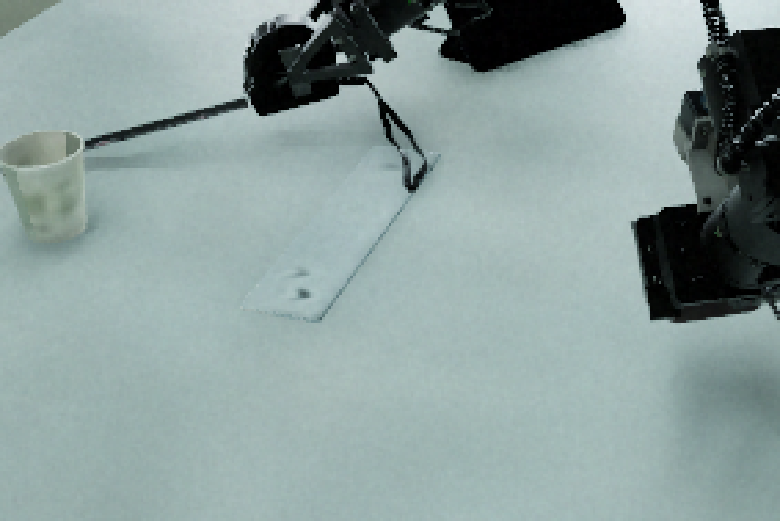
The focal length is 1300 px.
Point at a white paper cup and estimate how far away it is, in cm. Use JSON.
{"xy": [42, 210], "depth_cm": 112.2}
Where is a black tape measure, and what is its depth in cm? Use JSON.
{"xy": [285, 34], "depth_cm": 122.4}
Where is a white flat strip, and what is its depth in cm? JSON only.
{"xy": [376, 183], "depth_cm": 121.5}
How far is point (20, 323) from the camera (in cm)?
103.5
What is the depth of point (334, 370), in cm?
96.8
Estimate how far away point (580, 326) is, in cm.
100.8
